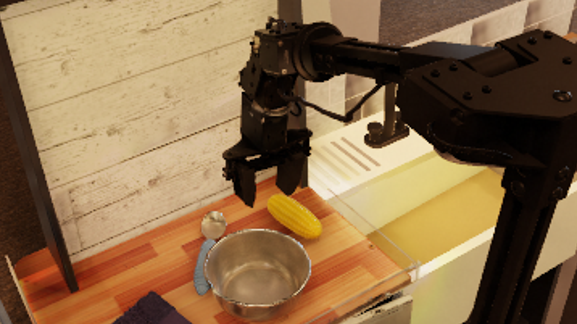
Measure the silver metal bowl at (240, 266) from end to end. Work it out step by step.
True size: about 11.5 cm
Edge pixels: (222, 237), (293, 308)
Size in pixels = sqrt((293 - 222)^2 + (308 - 237)^2) = 100 px
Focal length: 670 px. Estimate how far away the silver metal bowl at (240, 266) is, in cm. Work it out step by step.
Depth = focal length * true size / size in pixels = 670 * 11.5 / 100 = 77.0 cm
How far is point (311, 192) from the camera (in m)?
0.899
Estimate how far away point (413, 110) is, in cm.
35.8
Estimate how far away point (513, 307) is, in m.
0.413
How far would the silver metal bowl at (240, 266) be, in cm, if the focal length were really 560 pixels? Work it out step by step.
Depth = focal length * true size / size in pixels = 560 * 11.5 / 100 = 64.4 cm
